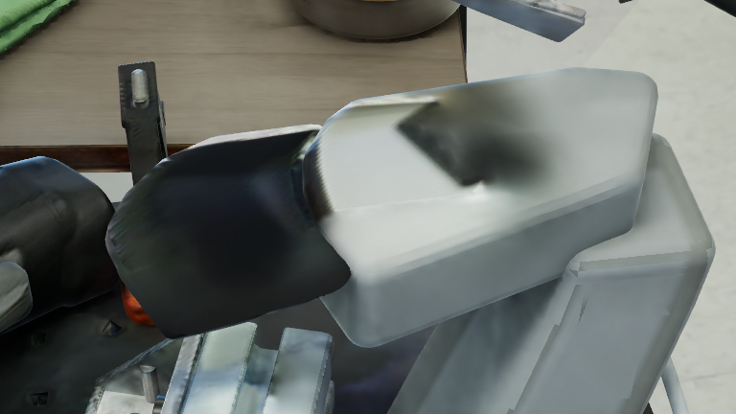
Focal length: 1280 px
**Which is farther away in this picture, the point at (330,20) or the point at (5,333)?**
the point at (330,20)

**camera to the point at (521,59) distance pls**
169.2cm

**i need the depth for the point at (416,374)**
38.5cm

